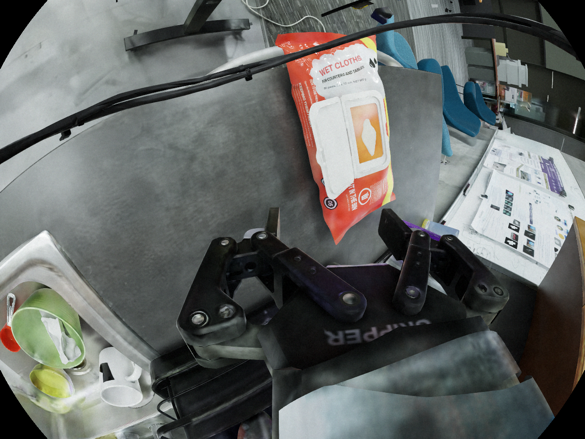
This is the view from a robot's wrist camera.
**Question:** Which is closer to the camera if you compare the point at (187, 63) and the point at (325, 15)? Answer in JSON.
**Answer:** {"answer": "point at (325, 15)"}

**Question:** what is distance of the point at (262, 419) to the camera
Report lengths in mm. Answer in JSON.
**Answer:** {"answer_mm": 161}

**Question:** Give the depth of the point at (58, 250) relative to the camera. Report lengths in mm. Answer in JSON.
**Answer:** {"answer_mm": 136}

**Question:** I need to know if the point at (327, 297) is closer than 180 millimeters to the camera. Answer in JSON.
**Answer:** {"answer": true}

**Question:** The point at (107, 375) or the point at (62, 150): which one is farther away from the camera? Answer in JSON.
**Answer:** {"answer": "point at (107, 375)"}

**Question:** What distance is there between the point at (262, 419) and the point at (107, 375)? Report lengths in mm. Answer in JSON.
**Answer:** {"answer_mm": 331}

**Question:** What distance is there between the point at (62, 150) and the point at (187, 63)? Report lengths in mm. Answer in JSON.
**Answer:** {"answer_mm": 964}

